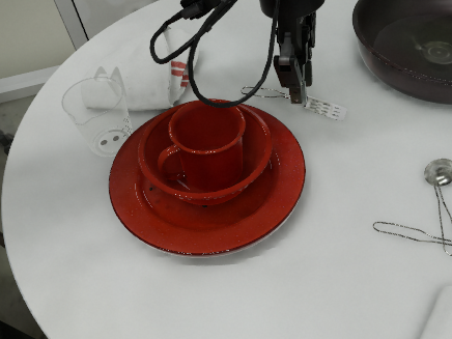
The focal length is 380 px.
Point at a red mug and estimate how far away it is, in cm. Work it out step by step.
Location: (192, 119)
Endpoints: (171, 139), (242, 153)
Apparent size = sqrt((242 - 171)**2 + (153 - 139)**2) = 72 px
Physical size ~ 9.0 cm
Distance = focal length * physical size / apparent size = 380 * 9.0 / 72 = 47.5 cm
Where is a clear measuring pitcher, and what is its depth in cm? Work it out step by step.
Location: (110, 115)
Endpoints: (84, 78), (125, 139)
Apparent size = sqrt((125 - 84)**2 + (139 - 78)**2) = 73 px
Physical size ~ 9.9 cm
Distance = focal length * physical size / apparent size = 380 * 9.9 / 73 = 51.5 cm
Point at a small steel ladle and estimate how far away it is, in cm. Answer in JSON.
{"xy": [436, 175], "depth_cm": 51.2}
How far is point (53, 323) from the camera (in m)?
0.438
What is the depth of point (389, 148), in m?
0.551
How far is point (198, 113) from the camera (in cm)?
48.8
